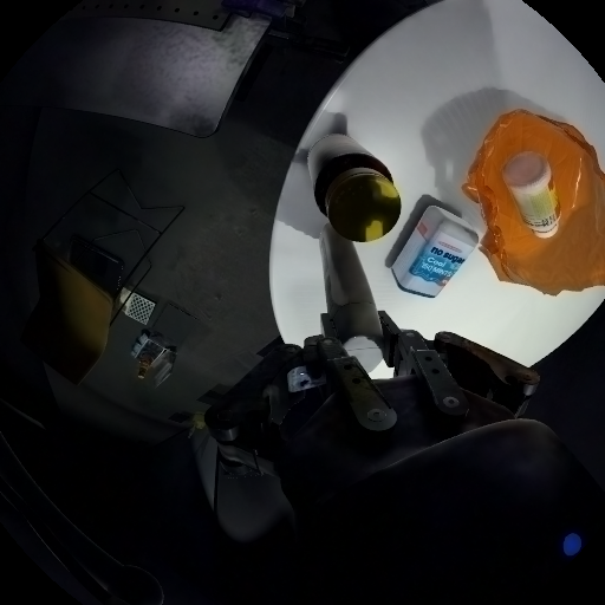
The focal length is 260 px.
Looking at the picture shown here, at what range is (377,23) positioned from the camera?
617mm

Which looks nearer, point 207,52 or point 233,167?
point 207,52

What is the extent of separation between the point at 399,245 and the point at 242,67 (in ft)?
0.915

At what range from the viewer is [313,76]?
0.830 meters

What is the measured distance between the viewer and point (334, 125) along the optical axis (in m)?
0.177

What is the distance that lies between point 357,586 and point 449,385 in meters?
0.071

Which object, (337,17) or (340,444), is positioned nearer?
(340,444)

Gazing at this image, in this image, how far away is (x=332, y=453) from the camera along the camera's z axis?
0.062m

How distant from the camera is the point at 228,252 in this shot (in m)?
1.481

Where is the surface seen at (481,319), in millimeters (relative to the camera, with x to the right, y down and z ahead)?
(312, 30, 374)

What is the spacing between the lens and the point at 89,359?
82.9 centimetres

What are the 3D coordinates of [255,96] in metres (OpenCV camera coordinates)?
(-0.210, -0.928, 0.886)

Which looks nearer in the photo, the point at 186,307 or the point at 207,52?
the point at 207,52

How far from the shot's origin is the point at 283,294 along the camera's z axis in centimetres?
31.5

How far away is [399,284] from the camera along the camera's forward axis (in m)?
0.260

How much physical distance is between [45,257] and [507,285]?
1.325 metres

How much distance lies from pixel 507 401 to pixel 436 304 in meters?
0.292
